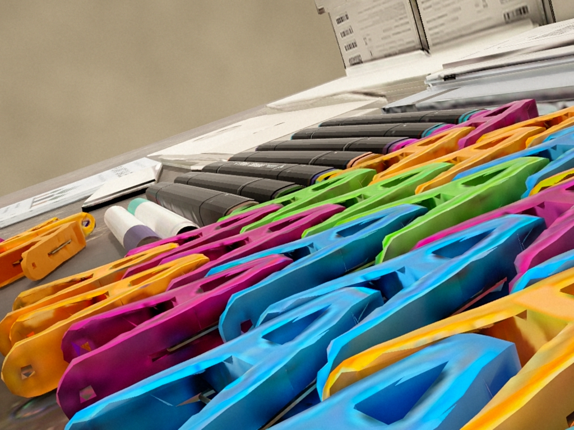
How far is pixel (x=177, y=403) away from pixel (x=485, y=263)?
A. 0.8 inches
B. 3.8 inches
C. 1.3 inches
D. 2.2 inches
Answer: D
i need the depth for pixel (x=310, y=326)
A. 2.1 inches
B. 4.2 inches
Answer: B
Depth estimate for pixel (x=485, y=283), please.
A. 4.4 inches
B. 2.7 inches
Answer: A
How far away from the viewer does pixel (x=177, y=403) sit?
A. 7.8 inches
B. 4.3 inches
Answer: B
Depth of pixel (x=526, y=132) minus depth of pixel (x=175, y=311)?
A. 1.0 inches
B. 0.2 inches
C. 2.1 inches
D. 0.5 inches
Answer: C
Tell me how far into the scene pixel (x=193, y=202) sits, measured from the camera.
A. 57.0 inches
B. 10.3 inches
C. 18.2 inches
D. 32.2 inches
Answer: B
